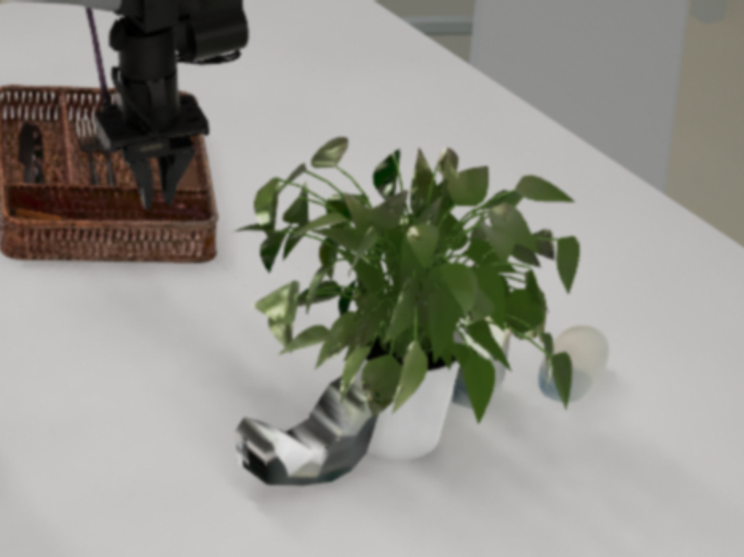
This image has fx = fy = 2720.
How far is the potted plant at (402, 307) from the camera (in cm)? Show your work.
Real size ≈ 27.3 cm
Edge pixels: (393, 459), (410, 185)
Size in the image = sqrt((410 - 393)^2 + (459 - 185)^2) = 275 px
Depth = focal length * real size / size in the image = 2720 * 27.3 / 275 = 270.0 cm
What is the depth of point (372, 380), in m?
2.592
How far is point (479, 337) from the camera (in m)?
2.644
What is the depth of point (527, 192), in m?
2.585
